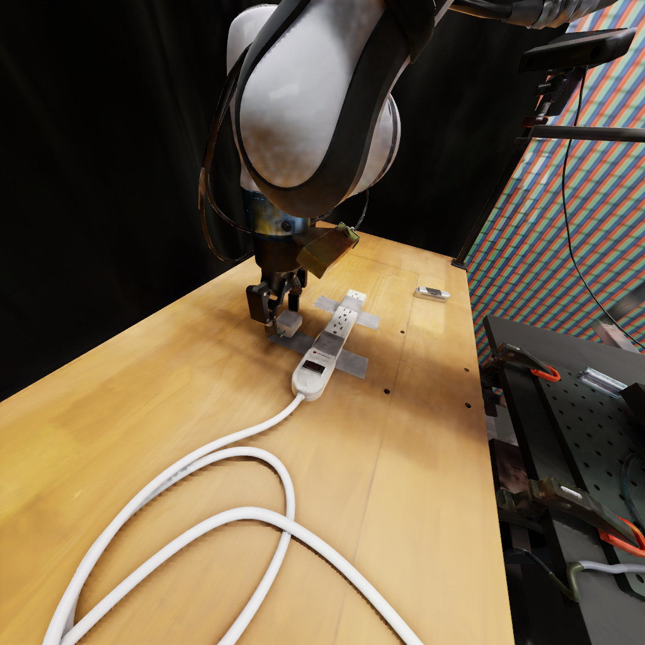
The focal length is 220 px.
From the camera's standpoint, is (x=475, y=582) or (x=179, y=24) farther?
(x=179, y=24)

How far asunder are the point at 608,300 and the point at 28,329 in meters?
1.550

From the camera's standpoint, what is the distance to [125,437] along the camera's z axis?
0.882ft

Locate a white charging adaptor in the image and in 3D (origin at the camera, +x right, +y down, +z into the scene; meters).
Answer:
(291, 320), at (-0.057, -0.003, 0.417)

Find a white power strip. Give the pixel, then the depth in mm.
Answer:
(305, 385), 319 mm

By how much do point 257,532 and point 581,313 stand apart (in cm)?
129.3

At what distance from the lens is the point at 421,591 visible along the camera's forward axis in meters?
0.207

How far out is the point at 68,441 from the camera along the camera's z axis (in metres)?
0.259

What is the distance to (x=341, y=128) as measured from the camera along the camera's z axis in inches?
4.96

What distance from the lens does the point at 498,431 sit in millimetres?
1143

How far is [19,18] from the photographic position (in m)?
0.228

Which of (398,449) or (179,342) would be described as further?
(179,342)

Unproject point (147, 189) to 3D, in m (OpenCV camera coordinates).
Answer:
(-0.294, -0.224, 0.376)

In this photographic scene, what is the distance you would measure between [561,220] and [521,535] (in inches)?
36.92

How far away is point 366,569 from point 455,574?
0.288 ft

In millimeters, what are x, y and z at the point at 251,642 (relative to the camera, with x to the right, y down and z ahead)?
(-56, 252, 176)

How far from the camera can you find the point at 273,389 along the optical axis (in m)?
0.339

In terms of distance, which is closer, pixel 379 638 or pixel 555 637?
pixel 379 638

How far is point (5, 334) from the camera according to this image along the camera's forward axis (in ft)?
0.963
